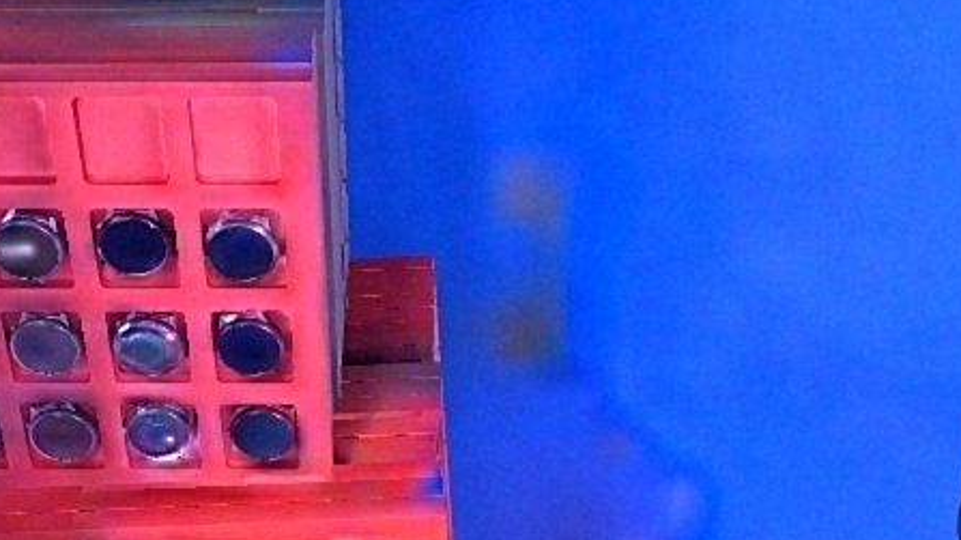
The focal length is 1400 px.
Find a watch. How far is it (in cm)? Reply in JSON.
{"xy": [37, 338], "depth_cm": 91.2}
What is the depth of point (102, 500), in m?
0.97
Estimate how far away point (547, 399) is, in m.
1.33
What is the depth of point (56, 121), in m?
0.83
